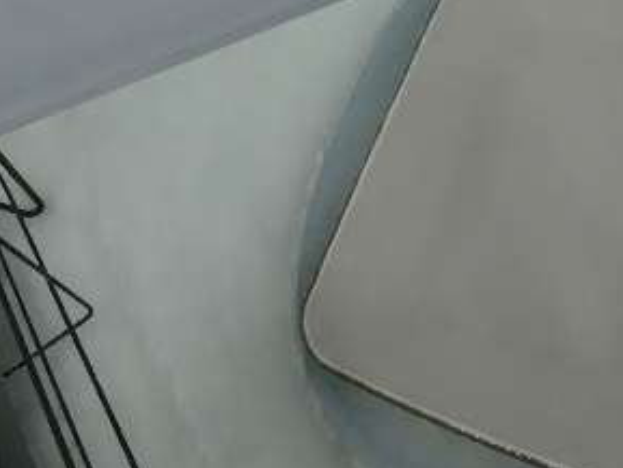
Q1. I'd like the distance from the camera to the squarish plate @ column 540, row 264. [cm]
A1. 26.4cm

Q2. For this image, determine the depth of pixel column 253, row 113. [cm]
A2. 34.9cm

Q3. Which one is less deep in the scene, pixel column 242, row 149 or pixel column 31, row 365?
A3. Pixel column 31, row 365

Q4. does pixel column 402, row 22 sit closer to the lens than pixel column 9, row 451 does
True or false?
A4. False

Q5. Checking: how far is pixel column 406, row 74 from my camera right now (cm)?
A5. 28.7cm

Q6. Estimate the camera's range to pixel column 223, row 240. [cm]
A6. 31.5cm

